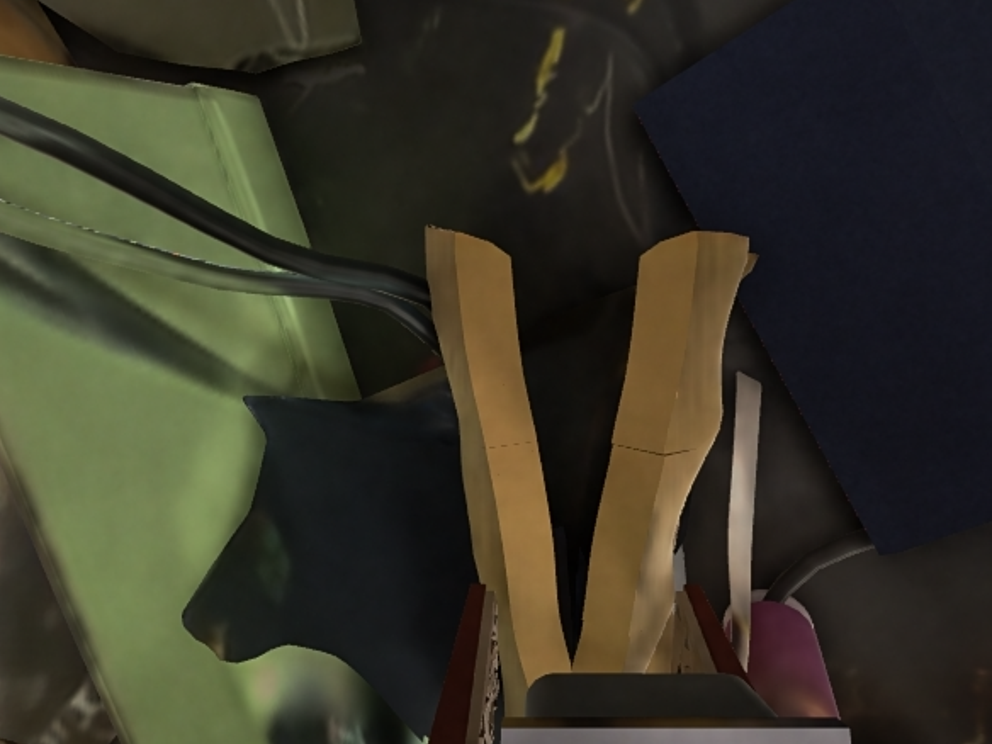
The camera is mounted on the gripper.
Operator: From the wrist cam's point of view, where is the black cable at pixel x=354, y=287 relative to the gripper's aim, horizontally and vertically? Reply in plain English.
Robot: Needs 50 millimeters left and 77 millimeters up to point at the black cable at pixel x=354, y=287.
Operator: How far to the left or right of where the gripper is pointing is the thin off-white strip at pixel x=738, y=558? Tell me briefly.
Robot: From here, 44 millimeters right.
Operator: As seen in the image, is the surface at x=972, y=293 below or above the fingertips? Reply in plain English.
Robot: In the image, the surface at x=972, y=293 is above the fingertips.
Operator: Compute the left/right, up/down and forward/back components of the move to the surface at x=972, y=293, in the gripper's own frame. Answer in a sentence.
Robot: Measured from the fingertips in the end effector's frame, the surface at x=972, y=293 lies 106 millimeters right, 71 millimeters up and 41 millimeters forward.
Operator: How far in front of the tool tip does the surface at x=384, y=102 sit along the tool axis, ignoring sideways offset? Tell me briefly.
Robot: Around 92 millimeters to go.
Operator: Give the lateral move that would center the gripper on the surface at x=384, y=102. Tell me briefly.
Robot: Just about 61 millimeters left.
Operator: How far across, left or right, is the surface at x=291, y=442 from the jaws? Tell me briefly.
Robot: Roughly 82 millimeters left.
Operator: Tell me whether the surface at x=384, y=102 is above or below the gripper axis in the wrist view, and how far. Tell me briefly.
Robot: Roughly 127 millimeters up.
